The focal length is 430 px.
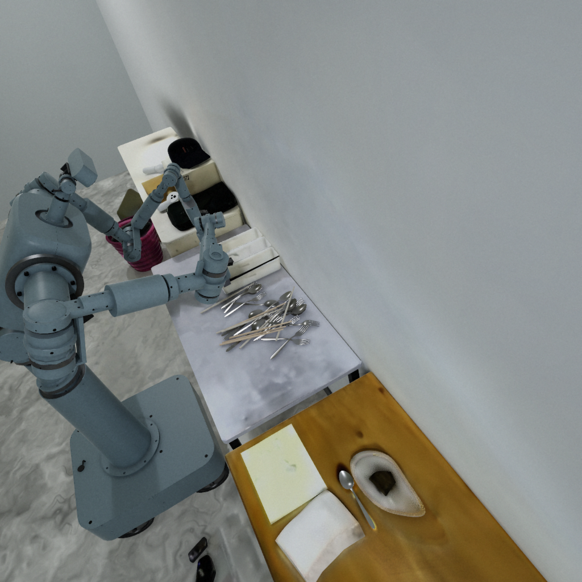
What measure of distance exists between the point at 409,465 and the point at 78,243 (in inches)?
39.99

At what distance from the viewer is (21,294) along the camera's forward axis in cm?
100.5

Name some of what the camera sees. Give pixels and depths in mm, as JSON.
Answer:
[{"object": "white tray", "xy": [246, 239], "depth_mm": 1920}, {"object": "white folded cloth", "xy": [321, 521], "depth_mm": 1018}, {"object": "small silver spoon", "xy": [346, 480], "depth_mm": 1094}, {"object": "yellow paper sheet", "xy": [294, 479], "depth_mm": 1122}]

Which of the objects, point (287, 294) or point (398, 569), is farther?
point (287, 294)

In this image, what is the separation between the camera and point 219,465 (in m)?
1.730

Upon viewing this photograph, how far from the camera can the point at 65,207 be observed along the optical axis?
1110 millimetres

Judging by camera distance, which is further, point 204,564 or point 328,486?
point 204,564

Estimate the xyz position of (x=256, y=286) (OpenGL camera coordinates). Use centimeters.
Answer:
(-13.7, 1.7, -170.2)

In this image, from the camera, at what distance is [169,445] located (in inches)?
68.35

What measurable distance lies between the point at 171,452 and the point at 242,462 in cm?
64.9

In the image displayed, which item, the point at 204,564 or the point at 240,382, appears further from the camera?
the point at 204,564

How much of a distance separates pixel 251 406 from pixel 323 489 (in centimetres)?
34.5

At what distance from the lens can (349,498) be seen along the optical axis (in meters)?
1.064

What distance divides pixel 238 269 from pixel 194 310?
0.818ft

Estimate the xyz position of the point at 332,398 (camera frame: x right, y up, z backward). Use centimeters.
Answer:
(12.5, -32.0, -127.5)

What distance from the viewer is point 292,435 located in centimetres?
121.2

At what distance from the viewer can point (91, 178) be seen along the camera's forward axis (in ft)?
3.423

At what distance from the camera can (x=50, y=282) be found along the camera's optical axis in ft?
3.201
